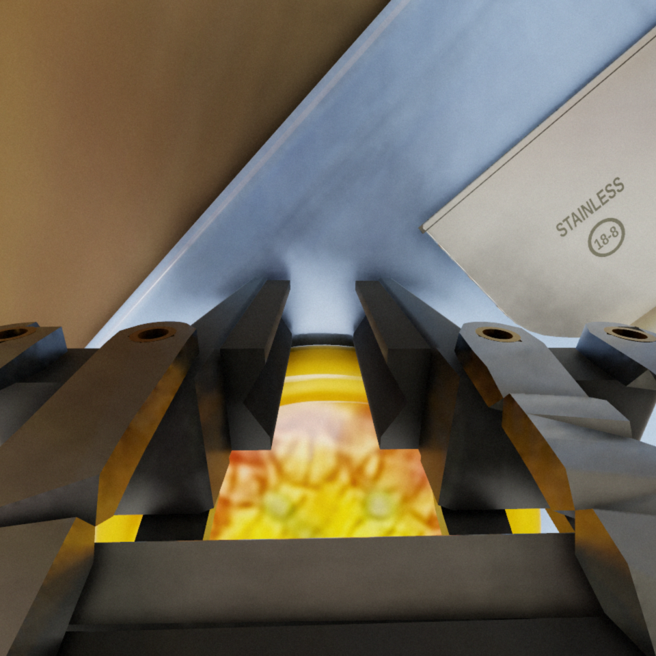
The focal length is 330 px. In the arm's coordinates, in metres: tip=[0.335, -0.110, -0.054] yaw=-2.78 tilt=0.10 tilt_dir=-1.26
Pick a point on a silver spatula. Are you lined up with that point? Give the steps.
Silver spatula: pixel (525, 222)
Where the gripper would land: (322, 309)
Offset right in the image ≈ 0.067 m
Offset up in the image ≈ 0.029 m
Image right, in the arm's axes = (cos(yaw), sin(yaw)) = (cos(-2.78), sin(-2.78)) = (-0.935, -0.354)
Image up, in the arm's axes = (-sin(yaw), cos(yaw)) = (0.354, -0.935)
Move = offset right × image right + offset up × image up = 0.067 × (-0.935, -0.354) + 0.029 × (0.354, -0.935) = (-0.052, -0.051) m
Target = tip + move = (0.335, -0.110) + (-0.052, -0.051) = (0.283, -0.161) m
Distance to move = √((-0.052)² + (-0.051)²) = 0.073 m
Lined up (within 0.02 m)? 0.073 ≥ 0.02, so no
